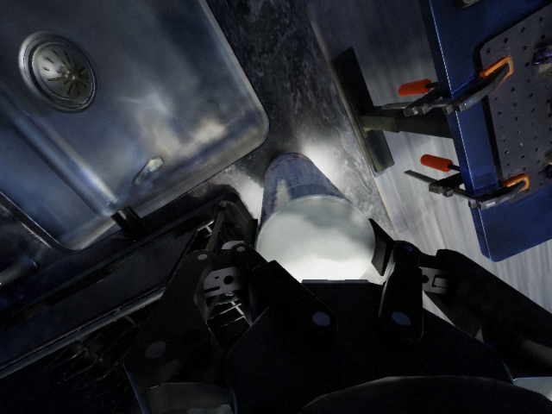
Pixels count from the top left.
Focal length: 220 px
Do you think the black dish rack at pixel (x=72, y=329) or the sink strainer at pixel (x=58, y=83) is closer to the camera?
The black dish rack.
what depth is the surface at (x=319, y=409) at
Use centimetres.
3.7 centimetres.
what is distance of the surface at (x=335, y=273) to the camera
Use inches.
5.7 inches.
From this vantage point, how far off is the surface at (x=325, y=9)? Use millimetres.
930 millimetres.
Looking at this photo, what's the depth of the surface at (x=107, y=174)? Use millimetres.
444 millimetres.
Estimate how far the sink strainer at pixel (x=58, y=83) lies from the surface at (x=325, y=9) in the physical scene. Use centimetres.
101.1 centimetres.
